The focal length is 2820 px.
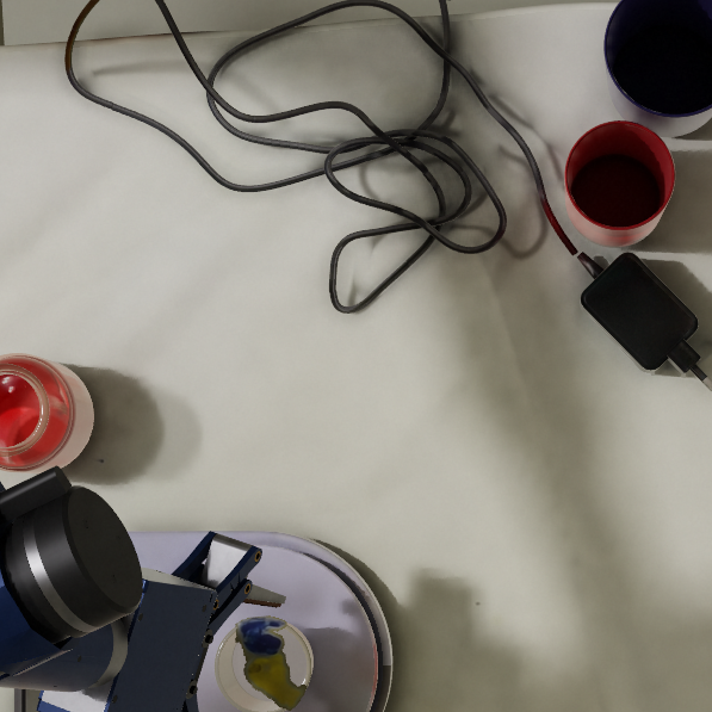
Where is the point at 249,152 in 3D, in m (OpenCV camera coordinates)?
(-0.065, -0.124, 1.718)

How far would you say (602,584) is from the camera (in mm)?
1691

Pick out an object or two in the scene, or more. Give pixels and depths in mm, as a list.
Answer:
- black power adapter (657, 319): 1652 mm
- dark blue tumbler (683, 64): 1699 mm
- red tumbler (614, 183): 1698 mm
- clear plastic cup (274, 668): 1607 mm

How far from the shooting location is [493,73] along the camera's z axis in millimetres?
1710

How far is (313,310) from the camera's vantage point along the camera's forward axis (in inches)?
67.36

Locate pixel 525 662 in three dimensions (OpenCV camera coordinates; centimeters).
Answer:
(10.2, 18.4, 169.2)

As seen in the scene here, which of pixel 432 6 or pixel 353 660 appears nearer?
pixel 353 660

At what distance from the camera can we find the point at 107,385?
5.635 feet

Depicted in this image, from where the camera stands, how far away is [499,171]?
5.601ft

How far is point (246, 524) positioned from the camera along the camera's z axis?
170.8 cm

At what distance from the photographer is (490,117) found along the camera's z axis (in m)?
1.709

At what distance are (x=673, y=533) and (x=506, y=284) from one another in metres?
0.181

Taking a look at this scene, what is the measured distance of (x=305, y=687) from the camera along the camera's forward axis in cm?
160.6

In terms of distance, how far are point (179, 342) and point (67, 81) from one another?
0.574ft

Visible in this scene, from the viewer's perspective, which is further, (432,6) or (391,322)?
(432,6)

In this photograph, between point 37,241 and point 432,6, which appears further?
point 432,6

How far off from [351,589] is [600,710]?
167 millimetres

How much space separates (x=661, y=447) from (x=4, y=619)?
0.567 meters
